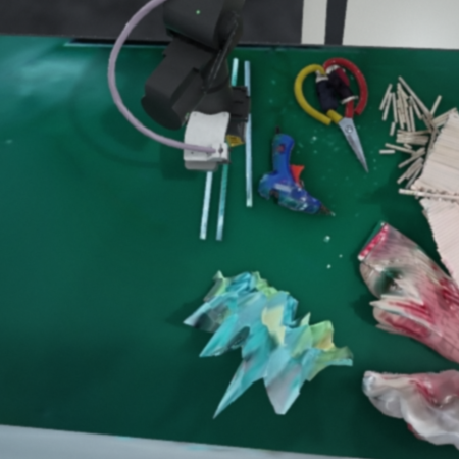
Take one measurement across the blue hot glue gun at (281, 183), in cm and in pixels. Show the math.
Real size ≈ 6.6 cm
Edge pixels: (261, 195), (299, 174)
Apparent size = √((299 − 261)² + (195 − 174)²) = 43 px
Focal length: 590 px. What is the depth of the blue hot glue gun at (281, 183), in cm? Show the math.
Depth = focal length × real size ÷ apparent size = 590 × 6.6 ÷ 43 = 90.6 cm
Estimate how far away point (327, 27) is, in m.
1.309
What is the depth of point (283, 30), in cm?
183.9
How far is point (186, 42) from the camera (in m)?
0.696
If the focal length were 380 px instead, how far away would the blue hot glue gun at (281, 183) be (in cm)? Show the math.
Depth = focal length × real size ÷ apparent size = 380 × 6.6 ÷ 43 = 58.3 cm
